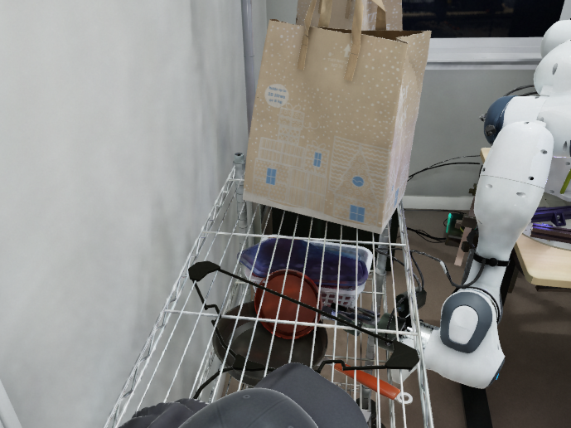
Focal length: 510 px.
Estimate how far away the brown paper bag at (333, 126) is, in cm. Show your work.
True size ≈ 35.1 cm
Opposite edges: (318, 218), (349, 29)
Size in the image = √((349 - 318)² + (218 - 29)²) = 192 px
Distance = focal length × true size / size in the image = 510 × 35.1 / 192 = 93.2 cm
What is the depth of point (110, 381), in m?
0.893
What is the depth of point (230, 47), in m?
1.847
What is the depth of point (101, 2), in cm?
80.1
